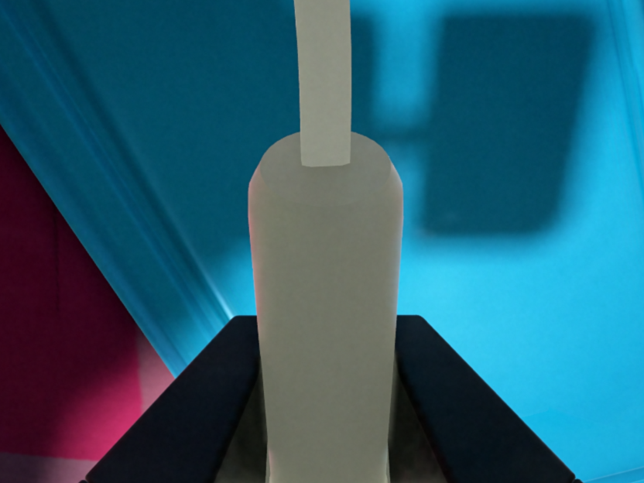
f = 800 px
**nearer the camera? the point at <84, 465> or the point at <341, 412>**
the point at <341, 412>

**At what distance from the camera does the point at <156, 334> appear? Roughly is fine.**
roughly 25 cm

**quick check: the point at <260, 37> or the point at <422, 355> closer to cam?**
the point at <422, 355>

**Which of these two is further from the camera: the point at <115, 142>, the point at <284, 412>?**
the point at <115, 142>

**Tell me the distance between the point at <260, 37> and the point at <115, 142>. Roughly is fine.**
roughly 5 cm

